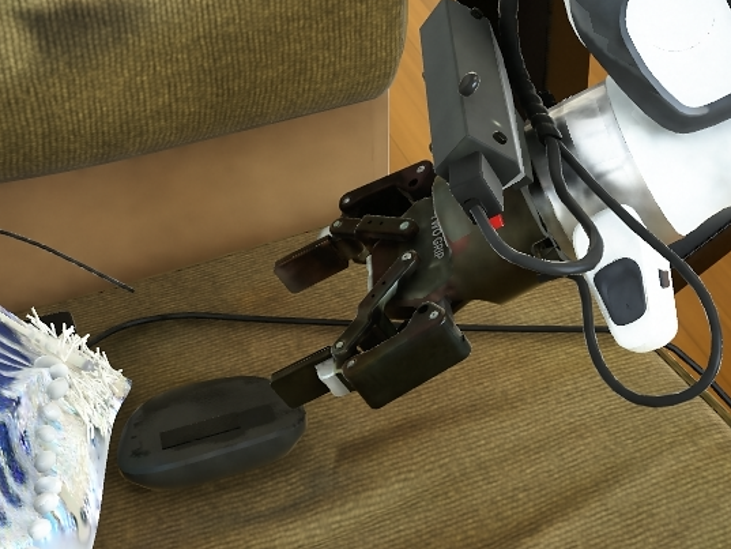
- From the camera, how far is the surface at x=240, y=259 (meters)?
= 1.137
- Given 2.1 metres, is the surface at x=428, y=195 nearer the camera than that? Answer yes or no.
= Yes.
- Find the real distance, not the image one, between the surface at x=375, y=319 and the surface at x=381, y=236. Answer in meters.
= 0.060
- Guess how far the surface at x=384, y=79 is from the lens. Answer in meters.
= 1.125
